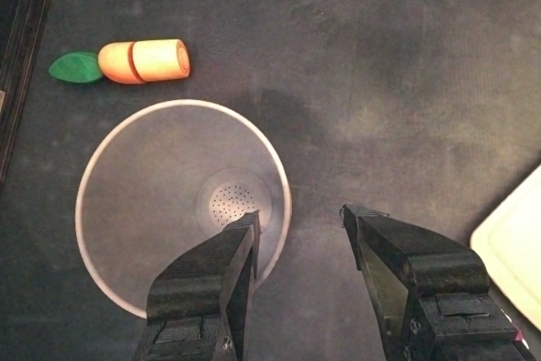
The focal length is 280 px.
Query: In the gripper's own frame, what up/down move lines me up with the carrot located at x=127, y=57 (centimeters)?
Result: 6.9 cm up
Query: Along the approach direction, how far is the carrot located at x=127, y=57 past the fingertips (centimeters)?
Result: approximately 14.6 cm
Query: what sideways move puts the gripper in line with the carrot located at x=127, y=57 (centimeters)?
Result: 15.0 cm to the left
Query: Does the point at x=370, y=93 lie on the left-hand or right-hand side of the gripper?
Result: right
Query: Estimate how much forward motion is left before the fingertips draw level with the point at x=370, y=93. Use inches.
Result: approximately 5.6 in
